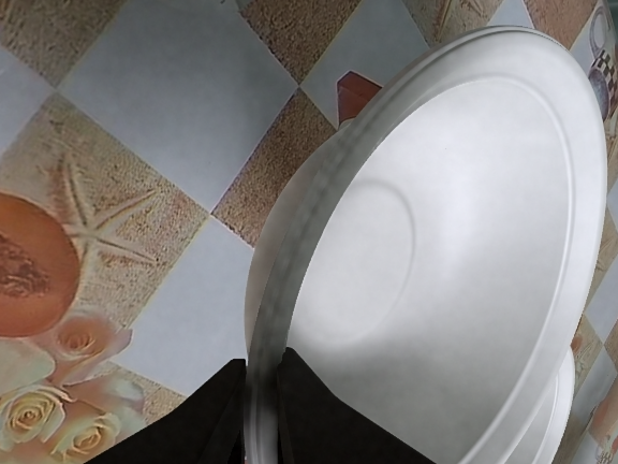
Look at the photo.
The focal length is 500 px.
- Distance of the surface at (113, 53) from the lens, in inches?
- About 6.1 inches
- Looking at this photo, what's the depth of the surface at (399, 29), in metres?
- About 0.229 metres
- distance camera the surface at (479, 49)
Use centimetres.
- About 9.9 centimetres
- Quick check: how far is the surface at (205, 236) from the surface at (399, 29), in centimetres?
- About 12.8 centimetres
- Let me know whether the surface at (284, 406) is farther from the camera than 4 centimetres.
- Yes
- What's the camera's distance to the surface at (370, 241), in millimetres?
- About 159 millimetres
